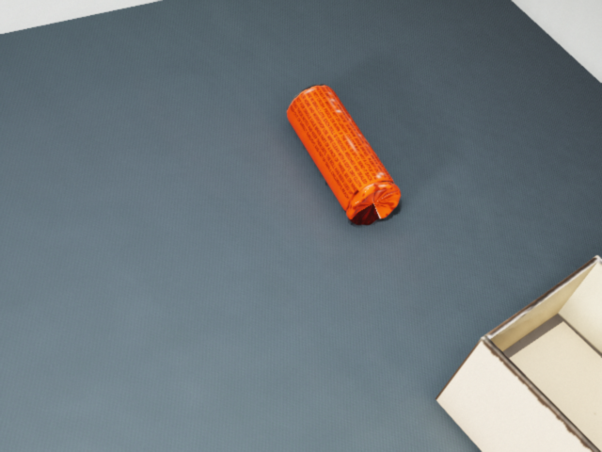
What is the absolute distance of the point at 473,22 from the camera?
0.487 m

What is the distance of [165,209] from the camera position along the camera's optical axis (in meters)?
0.350

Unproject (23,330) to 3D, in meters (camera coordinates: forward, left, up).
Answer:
(0.302, 0.076, -0.029)

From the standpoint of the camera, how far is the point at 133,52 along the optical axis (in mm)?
396

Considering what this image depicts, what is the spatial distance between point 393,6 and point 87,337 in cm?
23.1

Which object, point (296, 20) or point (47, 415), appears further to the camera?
point (296, 20)

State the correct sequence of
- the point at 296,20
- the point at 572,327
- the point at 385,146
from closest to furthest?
the point at 572,327 < the point at 385,146 < the point at 296,20

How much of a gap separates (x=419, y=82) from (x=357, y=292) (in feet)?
0.401

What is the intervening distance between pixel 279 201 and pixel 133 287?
67 millimetres

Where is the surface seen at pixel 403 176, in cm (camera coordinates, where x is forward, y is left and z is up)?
(40.0, -3.7, 1.8)

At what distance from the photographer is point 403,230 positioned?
14.98 inches

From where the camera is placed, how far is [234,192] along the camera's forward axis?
36.5 centimetres

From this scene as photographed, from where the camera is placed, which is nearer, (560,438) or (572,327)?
(560,438)

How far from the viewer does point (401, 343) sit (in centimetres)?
34.5

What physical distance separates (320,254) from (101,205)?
72mm

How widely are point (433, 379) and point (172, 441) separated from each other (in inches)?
3.48

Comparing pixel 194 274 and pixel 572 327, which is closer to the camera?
pixel 194 274

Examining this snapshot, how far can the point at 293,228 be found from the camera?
14.30 inches

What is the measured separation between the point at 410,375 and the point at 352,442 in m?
0.034

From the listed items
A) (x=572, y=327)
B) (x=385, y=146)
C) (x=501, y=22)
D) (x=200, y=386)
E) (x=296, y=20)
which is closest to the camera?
(x=200, y=386)

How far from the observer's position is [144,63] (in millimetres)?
394

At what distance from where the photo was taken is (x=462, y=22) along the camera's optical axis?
0.484 meters

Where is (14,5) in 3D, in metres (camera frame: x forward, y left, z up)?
(0.395, 0.103, 0.079)
